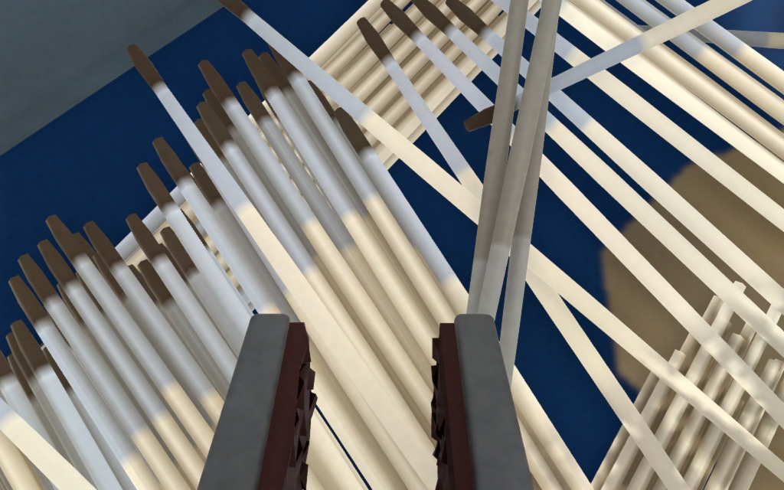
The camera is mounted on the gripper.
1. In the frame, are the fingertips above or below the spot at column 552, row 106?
below
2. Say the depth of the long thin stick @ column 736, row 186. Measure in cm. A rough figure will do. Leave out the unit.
18
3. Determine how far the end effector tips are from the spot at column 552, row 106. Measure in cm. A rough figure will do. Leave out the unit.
12
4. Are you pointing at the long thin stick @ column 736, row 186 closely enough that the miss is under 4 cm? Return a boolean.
false
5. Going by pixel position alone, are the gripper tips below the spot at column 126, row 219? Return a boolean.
true
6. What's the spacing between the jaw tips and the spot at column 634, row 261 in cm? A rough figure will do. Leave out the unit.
9
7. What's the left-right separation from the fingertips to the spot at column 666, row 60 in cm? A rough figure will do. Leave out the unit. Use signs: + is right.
7
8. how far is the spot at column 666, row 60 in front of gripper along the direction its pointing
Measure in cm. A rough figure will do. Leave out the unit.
10
